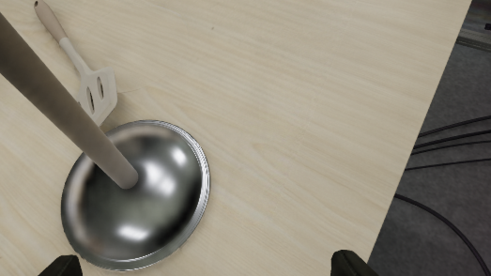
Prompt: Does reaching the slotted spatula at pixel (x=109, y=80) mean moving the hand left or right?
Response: left

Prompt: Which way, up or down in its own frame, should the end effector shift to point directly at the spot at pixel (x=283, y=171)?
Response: down

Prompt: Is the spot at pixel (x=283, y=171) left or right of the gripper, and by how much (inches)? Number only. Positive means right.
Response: +2.9

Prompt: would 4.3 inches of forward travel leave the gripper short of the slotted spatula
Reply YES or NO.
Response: YES

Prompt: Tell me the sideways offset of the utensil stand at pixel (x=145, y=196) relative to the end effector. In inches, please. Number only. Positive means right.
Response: -2.1

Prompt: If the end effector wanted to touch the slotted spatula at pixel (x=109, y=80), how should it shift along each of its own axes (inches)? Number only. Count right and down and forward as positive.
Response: [-4.0, +2.1, +10.2]

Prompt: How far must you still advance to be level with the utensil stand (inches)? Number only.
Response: 6.5

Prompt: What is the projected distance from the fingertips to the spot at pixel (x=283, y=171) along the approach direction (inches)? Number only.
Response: 7.3

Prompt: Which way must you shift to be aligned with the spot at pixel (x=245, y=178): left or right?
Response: right

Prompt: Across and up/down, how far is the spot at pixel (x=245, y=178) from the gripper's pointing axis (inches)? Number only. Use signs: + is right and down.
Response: [+1.5, +4.8]

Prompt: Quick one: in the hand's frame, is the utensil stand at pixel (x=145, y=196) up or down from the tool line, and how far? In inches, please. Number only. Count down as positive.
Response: +5.0

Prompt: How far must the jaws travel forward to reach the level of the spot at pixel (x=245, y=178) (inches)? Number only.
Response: 7.2

